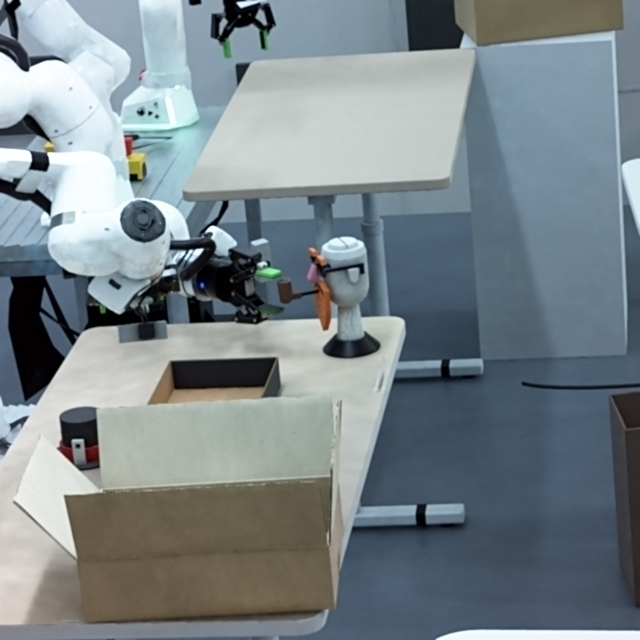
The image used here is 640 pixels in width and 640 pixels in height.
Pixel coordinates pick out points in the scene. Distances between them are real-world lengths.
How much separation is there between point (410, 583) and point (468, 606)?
0.602 feet

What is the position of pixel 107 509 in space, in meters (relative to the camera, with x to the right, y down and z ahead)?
(-0.288, 0.257, 3.336)

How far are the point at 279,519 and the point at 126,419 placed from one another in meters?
0.38

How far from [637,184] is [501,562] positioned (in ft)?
2.98

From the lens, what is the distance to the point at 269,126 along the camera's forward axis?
5.93m

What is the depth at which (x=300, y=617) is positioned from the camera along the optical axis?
3.39 meters

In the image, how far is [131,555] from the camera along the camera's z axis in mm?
3387

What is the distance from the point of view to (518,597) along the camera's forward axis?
5417 millimetres

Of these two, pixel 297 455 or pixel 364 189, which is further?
pixel 364 189

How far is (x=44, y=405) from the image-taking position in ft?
13.91

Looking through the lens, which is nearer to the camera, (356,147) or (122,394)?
(122,394)

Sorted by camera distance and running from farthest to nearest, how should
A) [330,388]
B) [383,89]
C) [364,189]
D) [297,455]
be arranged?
1. [383,89]
2. [364,189]
3. [330,388]
4. [297,455]

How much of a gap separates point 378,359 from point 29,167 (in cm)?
90.7

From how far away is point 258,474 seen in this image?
11.814ft

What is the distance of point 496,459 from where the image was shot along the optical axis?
615.2cm

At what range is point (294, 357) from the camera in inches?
171.52

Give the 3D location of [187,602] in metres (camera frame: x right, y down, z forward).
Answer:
(-0.183, 0.391, 3.409)
